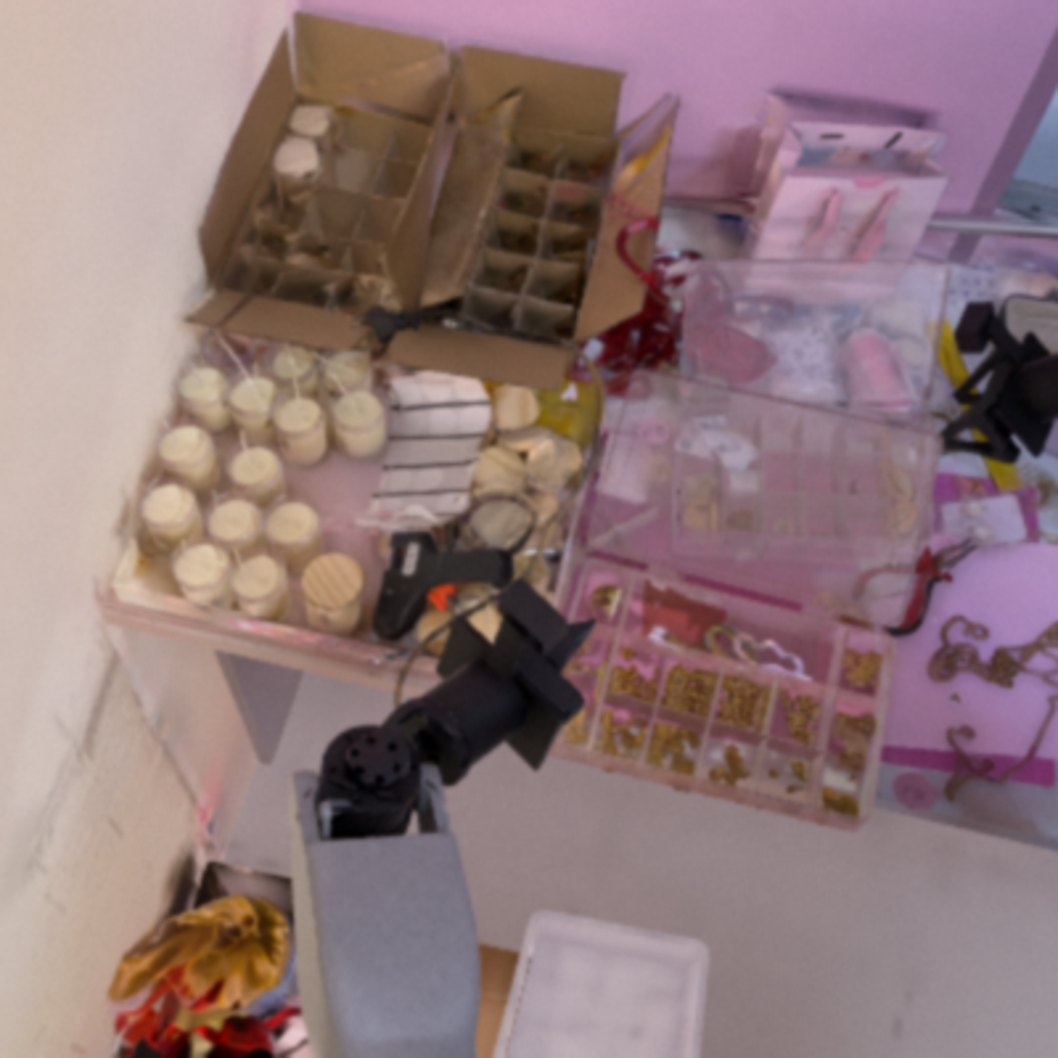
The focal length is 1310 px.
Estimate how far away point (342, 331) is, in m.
1.212
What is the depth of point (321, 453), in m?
1.266
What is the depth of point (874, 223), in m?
1.241
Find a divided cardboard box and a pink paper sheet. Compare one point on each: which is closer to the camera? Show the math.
Divided cardboard box: pixel (366, 257), depth ≈ 131.8 cm
Pink paper sheet: pixel (1001, 723), depth ≈ 116.3 cm
Depths: 116.3 < 131.8
Answer: pink paper sheet
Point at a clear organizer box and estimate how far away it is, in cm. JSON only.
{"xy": [860, 453], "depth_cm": 120.5}
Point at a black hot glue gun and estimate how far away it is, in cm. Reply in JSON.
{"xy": [416, 583], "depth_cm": 116.3}
